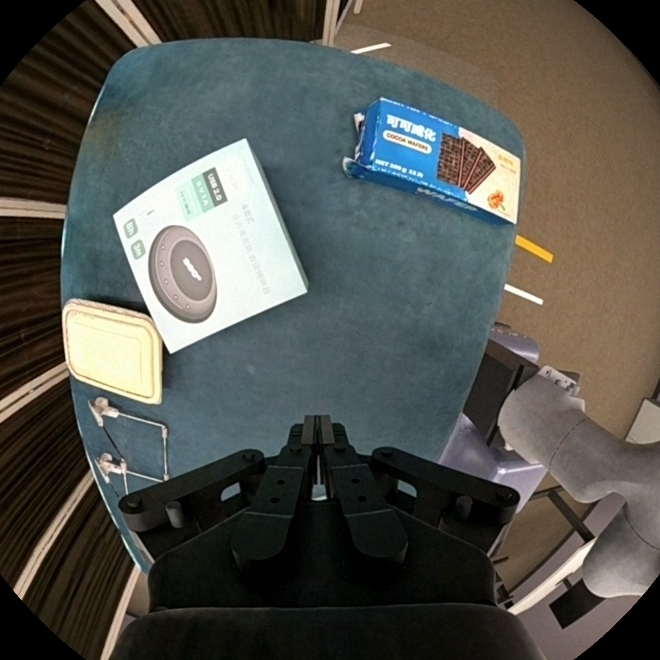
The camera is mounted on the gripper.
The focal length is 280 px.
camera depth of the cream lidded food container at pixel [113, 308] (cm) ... 28.7
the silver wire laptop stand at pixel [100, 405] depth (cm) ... 34.8
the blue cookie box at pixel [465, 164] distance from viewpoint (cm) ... 27.4
